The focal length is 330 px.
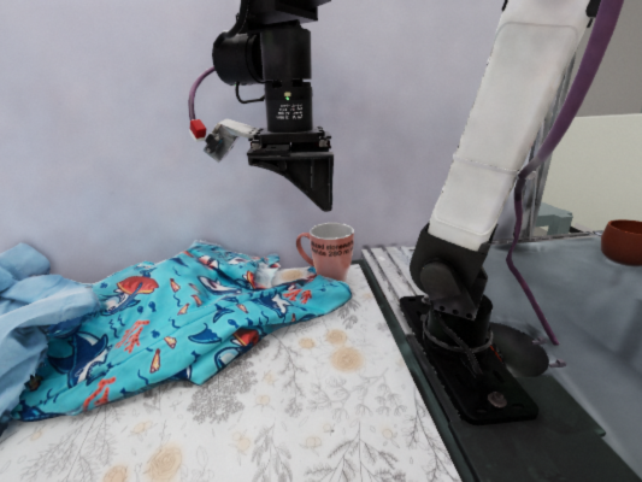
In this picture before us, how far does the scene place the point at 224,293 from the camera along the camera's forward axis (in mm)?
464

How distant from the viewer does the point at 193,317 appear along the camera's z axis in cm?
37.8

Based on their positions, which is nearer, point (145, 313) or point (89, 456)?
point (89, 456)

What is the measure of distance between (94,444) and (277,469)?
174 millimetres

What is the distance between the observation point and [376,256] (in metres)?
0.63

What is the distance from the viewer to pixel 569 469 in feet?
0.88

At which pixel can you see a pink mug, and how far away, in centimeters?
(333, 263), 50.2 centimeters

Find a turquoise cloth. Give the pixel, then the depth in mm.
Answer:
[189,297], 408 mm

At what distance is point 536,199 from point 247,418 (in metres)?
0.65

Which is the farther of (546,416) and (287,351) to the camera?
(287,351)

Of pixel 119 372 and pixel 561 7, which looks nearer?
pixel 561 7

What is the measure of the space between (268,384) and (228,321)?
0.09 meters

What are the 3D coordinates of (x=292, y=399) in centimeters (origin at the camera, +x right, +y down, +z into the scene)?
(-3.0, 16.2, 33.2)

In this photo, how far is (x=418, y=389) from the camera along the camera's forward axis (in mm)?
352

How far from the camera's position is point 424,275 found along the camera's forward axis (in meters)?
0.33

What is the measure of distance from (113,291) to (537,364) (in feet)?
1.95

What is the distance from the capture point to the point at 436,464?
271 millimetres

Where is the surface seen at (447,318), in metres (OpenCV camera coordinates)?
(0.134, 0.083, 0.351)

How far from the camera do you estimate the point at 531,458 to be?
275mm
